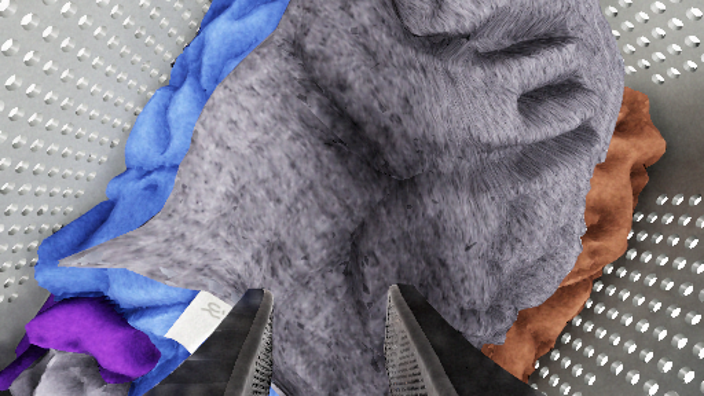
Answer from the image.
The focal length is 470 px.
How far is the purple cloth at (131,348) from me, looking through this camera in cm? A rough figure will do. 24 cm
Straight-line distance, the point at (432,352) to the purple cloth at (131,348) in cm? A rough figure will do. 20 cm
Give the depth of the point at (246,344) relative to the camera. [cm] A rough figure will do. 9 cm
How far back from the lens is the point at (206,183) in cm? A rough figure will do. 21 cm
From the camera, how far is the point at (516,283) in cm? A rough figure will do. 22 cm
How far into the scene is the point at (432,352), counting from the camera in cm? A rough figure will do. 9 cm
